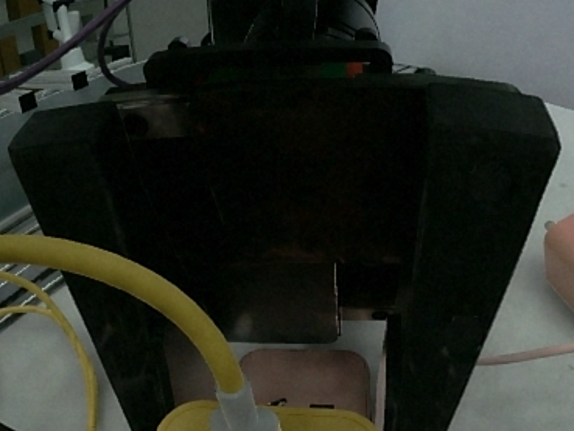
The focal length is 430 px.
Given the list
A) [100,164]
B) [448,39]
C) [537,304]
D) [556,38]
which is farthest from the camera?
[448,39]

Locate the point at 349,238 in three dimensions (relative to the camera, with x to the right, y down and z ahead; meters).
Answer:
(0.014, 0.005, 0.099)

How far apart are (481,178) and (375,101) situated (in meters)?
0.022

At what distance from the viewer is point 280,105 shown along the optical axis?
73 mm

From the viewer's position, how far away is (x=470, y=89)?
0.209 feet

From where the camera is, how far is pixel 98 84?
2.322 feet

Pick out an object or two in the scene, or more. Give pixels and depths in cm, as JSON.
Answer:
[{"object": "yellow charging cable", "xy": [156, 296], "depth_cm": 4.5}]

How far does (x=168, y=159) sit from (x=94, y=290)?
0.042 meters

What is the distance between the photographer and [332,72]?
7.4cm

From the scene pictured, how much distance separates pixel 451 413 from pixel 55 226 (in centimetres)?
8.8

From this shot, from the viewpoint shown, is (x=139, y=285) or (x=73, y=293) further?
(x=73, y=293)

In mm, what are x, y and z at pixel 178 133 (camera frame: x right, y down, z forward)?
(-23, -17, 88)

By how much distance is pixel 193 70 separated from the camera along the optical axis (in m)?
0.084

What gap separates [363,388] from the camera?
0.409ft

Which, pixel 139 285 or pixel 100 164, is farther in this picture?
pixel 100 164

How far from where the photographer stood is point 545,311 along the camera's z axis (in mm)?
178

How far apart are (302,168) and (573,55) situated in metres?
0.597

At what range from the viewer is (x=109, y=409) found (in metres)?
0.155
